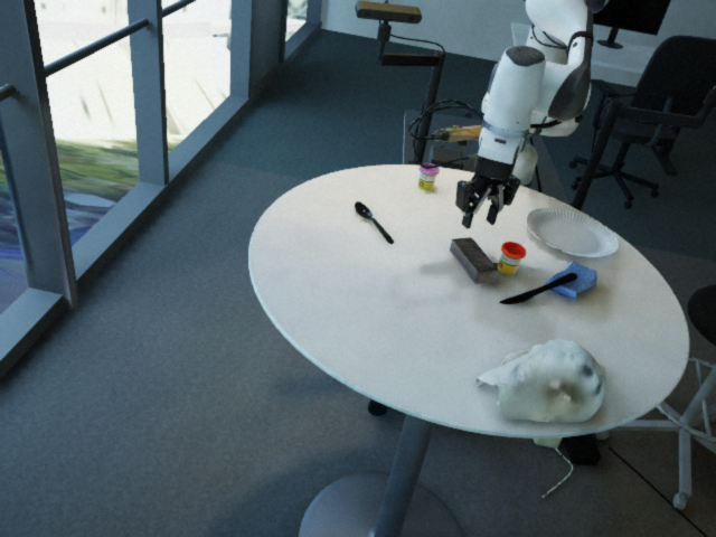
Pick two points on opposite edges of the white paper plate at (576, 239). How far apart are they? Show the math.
True span ≈ 21.9 cm
Opposite edges: (527, 216), (618, 250)
Apparent span = √((618 - 527)² + (250 - 216)²) = 97 px
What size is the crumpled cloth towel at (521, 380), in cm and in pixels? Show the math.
True span ≈ 20.4 cm
Opposite edges: (476, 380), (605, 380)
Apparent span = 605 - 476 = 129 px
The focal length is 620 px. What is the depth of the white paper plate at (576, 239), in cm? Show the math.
Depth = focal length × true span / apparent span = 620 × 21.9 / 97 = 140.0 cm
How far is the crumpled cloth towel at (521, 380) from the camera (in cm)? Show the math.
Depth = focal length × true span / apparent span = 620 × 20.4 / 129 = 98.0 cm
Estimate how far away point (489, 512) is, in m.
2.098
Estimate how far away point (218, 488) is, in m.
2.033
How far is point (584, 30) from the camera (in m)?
1.204
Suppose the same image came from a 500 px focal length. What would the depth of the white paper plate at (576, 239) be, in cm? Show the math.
Depth = focal length × true span / apparent span = 500 × 21.9 / 97 = 112.9 cm
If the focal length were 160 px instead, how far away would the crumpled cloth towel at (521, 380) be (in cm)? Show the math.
Depth = focal length × true span / apparent span = 160 × 20.4 / 129 = 25.3 cm
